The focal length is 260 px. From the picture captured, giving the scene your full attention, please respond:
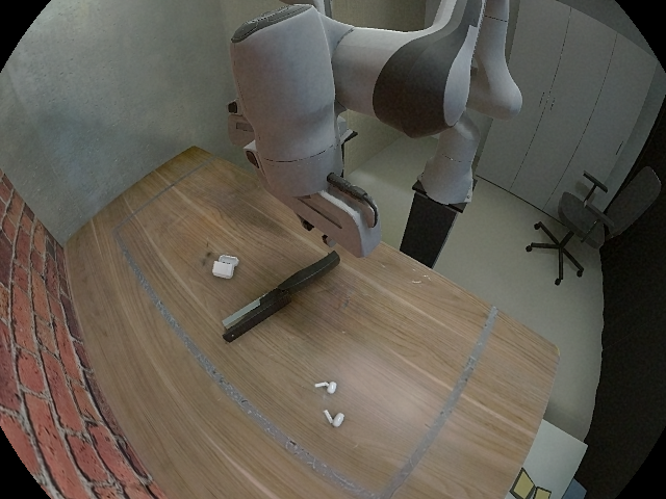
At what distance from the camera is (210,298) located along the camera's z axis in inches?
20.50

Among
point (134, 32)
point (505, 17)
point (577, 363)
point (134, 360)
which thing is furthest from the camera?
point (577, 363)

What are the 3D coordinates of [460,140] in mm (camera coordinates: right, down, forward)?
(318, -271, 555)

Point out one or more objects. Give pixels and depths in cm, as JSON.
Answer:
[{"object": "white earbud case", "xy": [227, 271], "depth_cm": 54.0}]

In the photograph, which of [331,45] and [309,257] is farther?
[309,257]

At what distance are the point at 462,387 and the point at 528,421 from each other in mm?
177

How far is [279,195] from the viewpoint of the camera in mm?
351

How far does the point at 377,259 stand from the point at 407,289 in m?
0.100

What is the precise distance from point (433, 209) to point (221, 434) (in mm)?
772

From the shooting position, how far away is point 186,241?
627 millimetres

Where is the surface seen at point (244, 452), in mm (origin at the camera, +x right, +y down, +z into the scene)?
(-151, 346, 328)

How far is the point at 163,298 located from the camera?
1.694 feet

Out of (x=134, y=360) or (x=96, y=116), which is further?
(x=96, y=116)

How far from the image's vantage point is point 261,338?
46.8cm

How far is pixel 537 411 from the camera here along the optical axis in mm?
335

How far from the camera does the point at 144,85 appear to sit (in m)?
0.657

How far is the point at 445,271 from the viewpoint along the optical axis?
1.589 metres

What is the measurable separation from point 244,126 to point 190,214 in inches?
14.67
